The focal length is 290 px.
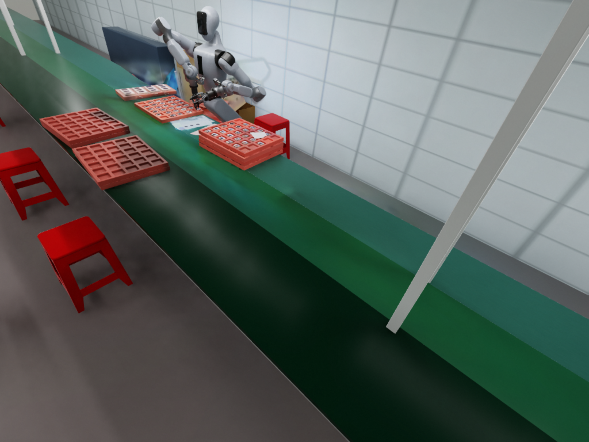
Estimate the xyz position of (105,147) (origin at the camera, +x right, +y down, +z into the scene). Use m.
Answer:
(-1.206, -0.472, 1.843)

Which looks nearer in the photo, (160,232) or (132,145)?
(160,232)

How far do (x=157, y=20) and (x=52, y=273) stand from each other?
1980mm

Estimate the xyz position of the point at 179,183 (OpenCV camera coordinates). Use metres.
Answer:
(-0.684, -0.220, 1.712)

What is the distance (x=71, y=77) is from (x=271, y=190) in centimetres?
274.6

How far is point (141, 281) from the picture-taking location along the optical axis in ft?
6.74

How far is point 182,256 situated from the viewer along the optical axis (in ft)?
4.22

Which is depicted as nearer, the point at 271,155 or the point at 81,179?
the point at 271,155

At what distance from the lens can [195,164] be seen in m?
1.89

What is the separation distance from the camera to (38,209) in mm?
2509

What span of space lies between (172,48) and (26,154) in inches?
57.81

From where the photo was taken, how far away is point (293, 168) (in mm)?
1981

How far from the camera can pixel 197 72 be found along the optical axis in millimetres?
2330

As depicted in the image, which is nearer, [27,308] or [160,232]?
[160,232]

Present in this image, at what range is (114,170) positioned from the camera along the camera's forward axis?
165.6 cm

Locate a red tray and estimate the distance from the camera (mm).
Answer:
(160, 118), 2323 mm

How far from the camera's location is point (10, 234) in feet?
7.41

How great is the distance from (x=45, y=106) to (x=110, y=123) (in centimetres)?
73.8
